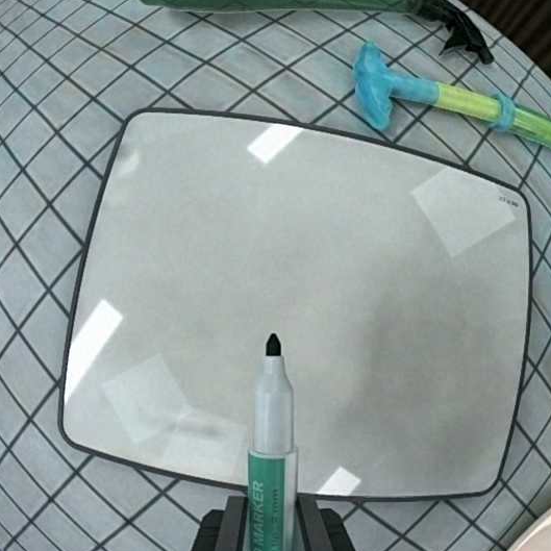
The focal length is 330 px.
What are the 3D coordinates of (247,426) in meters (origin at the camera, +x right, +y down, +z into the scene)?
(-0.015, 0.081, 0.166)

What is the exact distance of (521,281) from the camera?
0.618 feet

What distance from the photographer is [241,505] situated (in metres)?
0.081

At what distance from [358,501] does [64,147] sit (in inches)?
11.99

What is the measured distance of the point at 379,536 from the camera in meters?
0.163

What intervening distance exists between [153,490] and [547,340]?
293mm

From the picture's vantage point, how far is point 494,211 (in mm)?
195

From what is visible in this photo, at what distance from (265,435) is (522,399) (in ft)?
0.689

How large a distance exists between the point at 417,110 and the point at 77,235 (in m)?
0.250

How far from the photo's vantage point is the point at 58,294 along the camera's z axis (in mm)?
178

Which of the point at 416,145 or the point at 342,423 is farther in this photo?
the point at 416,145

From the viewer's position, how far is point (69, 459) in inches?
6.34

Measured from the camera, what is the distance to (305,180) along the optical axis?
190 millimetres

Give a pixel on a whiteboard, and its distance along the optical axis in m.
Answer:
(156, 377), 0.168 m

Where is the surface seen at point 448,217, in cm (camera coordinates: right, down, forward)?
(11.0, -3.8, 19.2)

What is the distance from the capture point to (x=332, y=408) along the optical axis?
0.170 m
